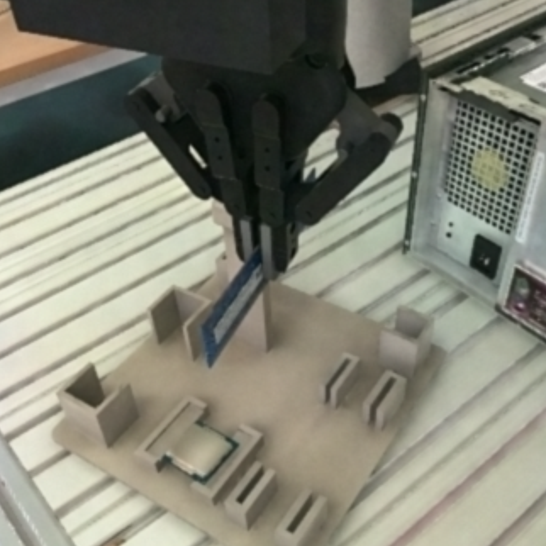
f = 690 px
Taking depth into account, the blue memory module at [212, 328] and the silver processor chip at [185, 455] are 164 millimetres apart.
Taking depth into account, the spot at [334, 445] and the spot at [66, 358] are 234 millimetres apart.
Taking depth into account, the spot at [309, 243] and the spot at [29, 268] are 256 millimetres apart.
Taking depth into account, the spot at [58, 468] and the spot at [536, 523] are 317 millimetres apart.
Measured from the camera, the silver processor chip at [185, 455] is 445 millimetres away.
